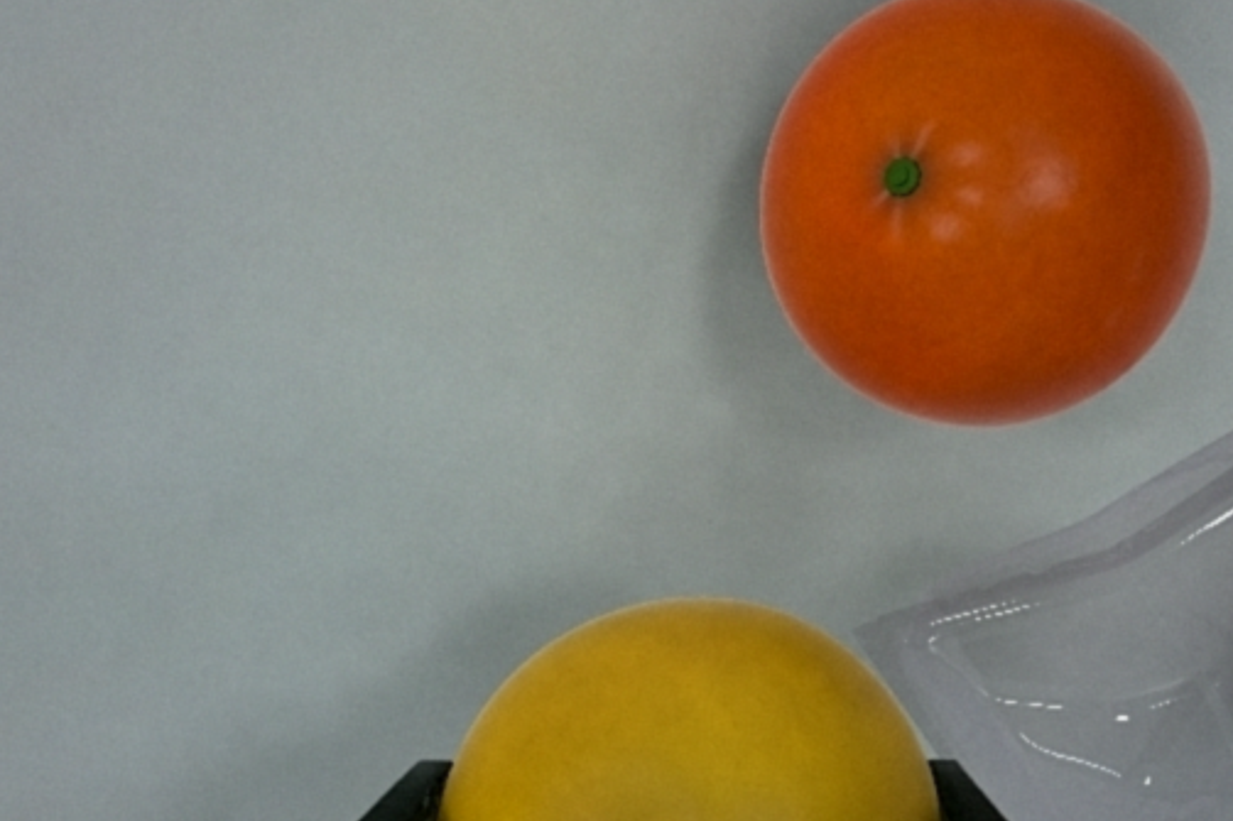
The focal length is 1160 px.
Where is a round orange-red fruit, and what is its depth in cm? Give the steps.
Location: (1045, 224)
Edges: (760, 203), (1210, 203)
Size in pixels = 1210 - 760 = 450 px
Actual size ~ 7.1 cm
Distance = focal length * actual size / size in pixels = 1160 * 7.1 / 450 = 18.3 cm
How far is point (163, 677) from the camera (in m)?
0.271
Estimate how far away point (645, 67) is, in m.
0.210
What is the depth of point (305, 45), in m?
0.191
